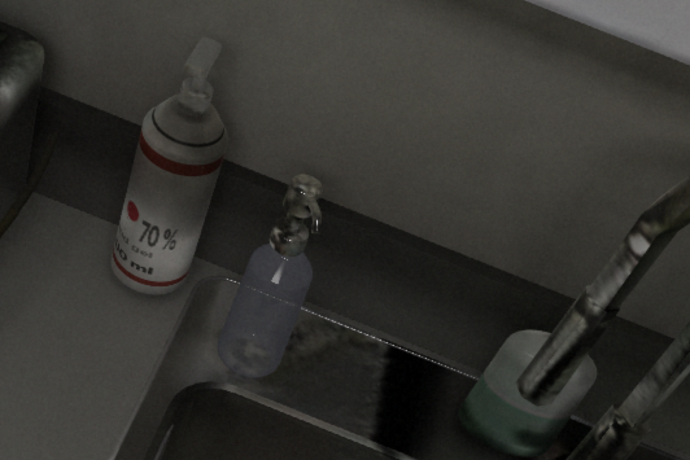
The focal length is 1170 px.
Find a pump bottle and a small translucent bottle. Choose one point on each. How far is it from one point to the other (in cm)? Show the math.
Pump bottle: at (162, 261), depth ≈ 104.1 cm
Small translucent bottle: at (261, 288), depth ≈ 96.1 cm
Offset in the image plane ≈ 9.1 cm
Depth offset = 104.1 − 96.1 = 8.0 cm
Total distance = √(offset in the image plane² + depth offset²) = √(9.1² + 8.0²) = 12.1 cm
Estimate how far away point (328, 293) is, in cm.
110.8
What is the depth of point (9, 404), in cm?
95.8
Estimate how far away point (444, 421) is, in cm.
106.4
